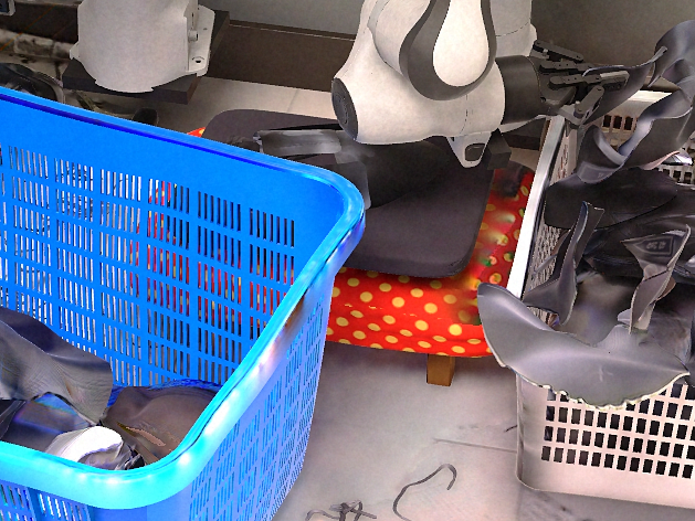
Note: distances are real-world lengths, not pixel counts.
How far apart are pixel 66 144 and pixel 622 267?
0.644 meters

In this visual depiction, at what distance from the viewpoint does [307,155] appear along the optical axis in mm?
2374

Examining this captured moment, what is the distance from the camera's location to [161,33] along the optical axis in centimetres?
248.3

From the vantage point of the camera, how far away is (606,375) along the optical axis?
1.958m

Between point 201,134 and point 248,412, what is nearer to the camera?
point 248,412

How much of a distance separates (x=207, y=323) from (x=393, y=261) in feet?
0.745

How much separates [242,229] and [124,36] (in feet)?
1.474

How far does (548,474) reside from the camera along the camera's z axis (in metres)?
2.210

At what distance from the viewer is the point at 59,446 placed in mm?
2157

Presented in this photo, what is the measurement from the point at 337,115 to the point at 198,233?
21.6 cm

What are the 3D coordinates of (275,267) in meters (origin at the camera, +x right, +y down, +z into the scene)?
(-0.080, 0.008, 2.146)

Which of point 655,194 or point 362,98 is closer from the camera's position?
point 362,98

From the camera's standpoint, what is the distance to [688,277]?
216.1cm

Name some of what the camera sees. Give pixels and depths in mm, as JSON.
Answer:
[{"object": "blue plastic basket", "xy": [193, 482], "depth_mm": 1829}, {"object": "white perforated basket", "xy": [528, 447], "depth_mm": 2192}, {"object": "grey curved sheet", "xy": [612, 376], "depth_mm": 1957}]

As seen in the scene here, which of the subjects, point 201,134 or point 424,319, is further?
point 201,134

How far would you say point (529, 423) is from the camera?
2.162 m

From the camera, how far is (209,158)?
83.01 inches

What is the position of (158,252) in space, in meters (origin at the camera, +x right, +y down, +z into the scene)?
(-0.215, -0.009, 2.207)
